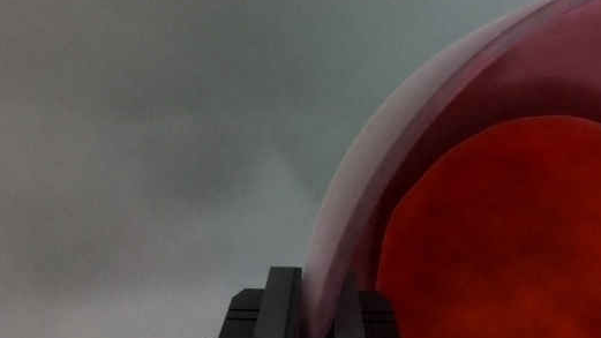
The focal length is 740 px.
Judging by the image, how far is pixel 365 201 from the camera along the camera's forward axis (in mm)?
120

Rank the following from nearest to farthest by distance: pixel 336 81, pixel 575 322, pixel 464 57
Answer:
pixel 464 57 → pixel 575 322 → pixel 336 81

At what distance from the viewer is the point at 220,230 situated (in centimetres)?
27.2

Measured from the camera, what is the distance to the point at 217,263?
0.899ft

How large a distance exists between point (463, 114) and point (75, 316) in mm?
158

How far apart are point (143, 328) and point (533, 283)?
166mm

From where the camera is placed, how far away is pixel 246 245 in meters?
0.275

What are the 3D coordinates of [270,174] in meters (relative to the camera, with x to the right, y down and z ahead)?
(-0.011, 0.002, 0.272)

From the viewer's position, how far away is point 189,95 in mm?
259

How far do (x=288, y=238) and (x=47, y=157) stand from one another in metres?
0.090

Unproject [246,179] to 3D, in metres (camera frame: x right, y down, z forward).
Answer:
(-0.020, 0.004, 0.270)

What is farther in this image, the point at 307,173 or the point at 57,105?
the point at 307,173

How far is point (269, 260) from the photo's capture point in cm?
27.8

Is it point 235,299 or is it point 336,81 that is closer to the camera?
point 235,299

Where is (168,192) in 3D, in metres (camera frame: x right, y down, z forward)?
(-0.047, 0.008, 0.265)

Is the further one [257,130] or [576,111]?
[257,130]

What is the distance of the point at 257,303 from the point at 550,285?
58 mm

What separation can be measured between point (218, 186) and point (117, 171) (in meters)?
0.036

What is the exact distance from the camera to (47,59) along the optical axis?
0.808ft

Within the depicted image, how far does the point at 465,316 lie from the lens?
0.152 meters

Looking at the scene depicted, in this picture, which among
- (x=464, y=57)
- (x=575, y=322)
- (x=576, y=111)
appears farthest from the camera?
(x=576, y=111)

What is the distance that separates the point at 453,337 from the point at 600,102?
0.082 metres

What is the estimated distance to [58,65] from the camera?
0.247 m
